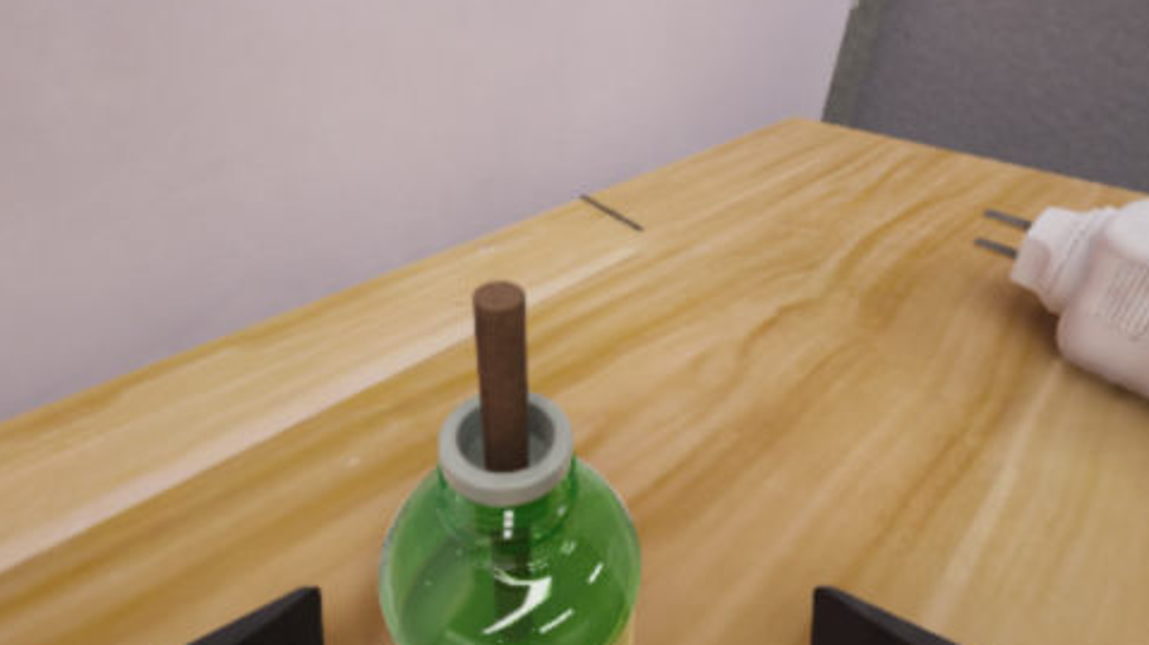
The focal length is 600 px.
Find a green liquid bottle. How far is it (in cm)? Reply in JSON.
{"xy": [550, 605], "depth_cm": 9.0}
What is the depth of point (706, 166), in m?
0.355
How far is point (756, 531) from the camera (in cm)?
14.2
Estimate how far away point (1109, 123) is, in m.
0.470
